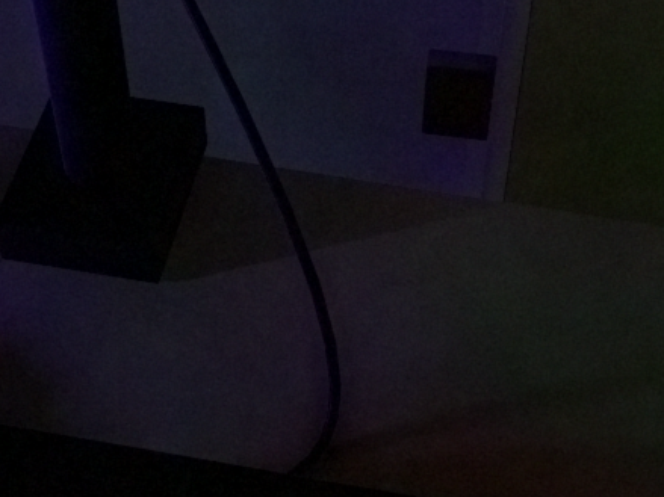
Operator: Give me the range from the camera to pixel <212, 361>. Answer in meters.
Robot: 0.592
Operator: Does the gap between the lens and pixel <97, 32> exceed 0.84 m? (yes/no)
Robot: no
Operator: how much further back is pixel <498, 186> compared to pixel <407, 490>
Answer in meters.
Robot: 0.825
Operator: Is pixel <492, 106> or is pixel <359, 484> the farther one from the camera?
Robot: pixel <492, 106>
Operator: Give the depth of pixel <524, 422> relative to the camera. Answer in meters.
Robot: 0.574
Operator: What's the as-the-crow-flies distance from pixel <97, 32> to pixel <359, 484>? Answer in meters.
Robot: 0.198
